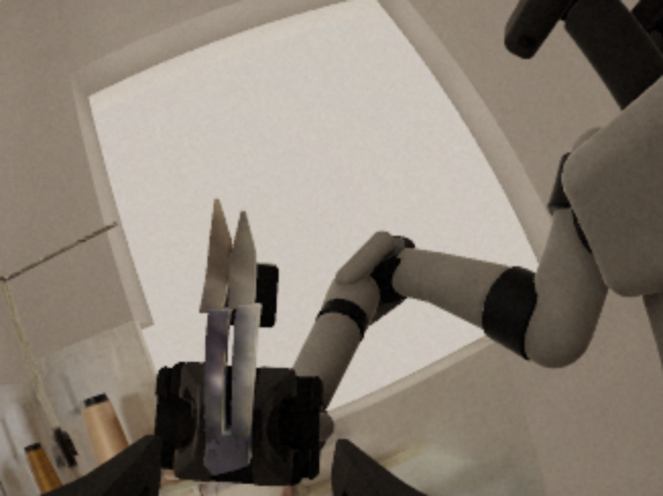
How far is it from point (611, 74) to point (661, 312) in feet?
0.62

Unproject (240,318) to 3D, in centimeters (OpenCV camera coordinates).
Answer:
(-3.2, 2.5, 14.3)

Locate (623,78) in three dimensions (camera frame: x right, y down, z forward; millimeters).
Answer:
(228, -126, 246)

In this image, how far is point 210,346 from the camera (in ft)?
0.46

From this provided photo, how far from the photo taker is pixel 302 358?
43.2 centimetres

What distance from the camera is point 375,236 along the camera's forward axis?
564 millimetres

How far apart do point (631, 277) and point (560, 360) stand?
123 millimetres

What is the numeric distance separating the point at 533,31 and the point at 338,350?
1.231 ft

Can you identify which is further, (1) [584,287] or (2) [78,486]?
(1) [584,287]

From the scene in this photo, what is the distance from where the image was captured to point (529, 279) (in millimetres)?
399

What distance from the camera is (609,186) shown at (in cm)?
26.1

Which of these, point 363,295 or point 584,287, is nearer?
point 584,287

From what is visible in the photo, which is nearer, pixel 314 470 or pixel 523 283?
pixel 314 470

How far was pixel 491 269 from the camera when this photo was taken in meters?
0.45

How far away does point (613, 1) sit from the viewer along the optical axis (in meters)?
0.23

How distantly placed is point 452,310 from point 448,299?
1.4 centimetres

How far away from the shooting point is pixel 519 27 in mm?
315
